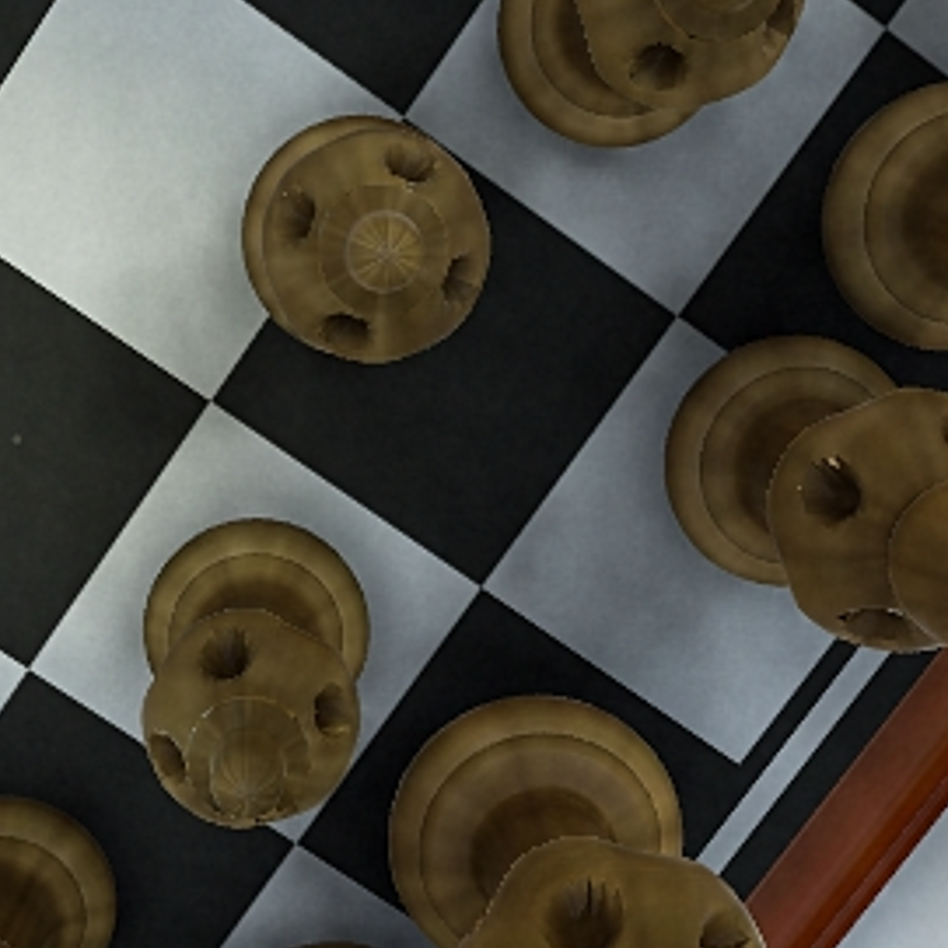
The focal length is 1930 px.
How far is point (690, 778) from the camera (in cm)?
24.1
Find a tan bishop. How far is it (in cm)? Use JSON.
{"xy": [872, 533], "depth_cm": 17.7}
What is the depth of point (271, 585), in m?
0.223
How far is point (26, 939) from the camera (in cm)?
22.1
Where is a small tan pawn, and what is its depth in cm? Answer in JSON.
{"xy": [351, 190], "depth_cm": 17.4}
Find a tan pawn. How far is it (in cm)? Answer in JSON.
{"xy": [215, 641], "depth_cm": 18.9}
